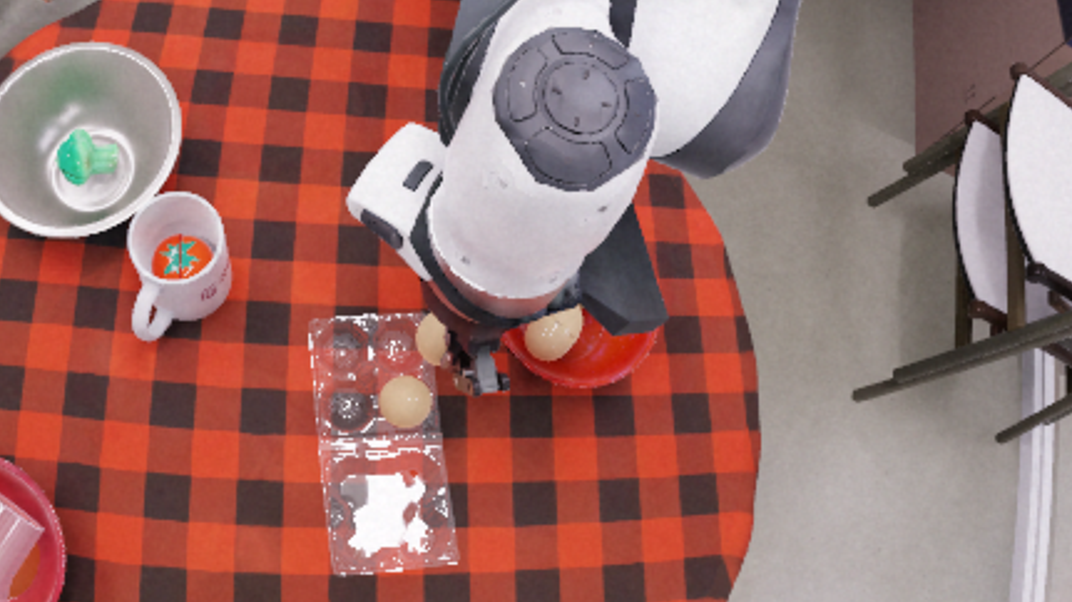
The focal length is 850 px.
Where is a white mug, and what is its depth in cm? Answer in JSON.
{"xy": [160, 210], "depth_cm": 66.4}
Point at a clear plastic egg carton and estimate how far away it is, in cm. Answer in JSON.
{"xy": [369, 478], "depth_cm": 69.1}
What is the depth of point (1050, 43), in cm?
165.6
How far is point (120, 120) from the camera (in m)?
0.76
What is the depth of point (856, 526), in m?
1.58
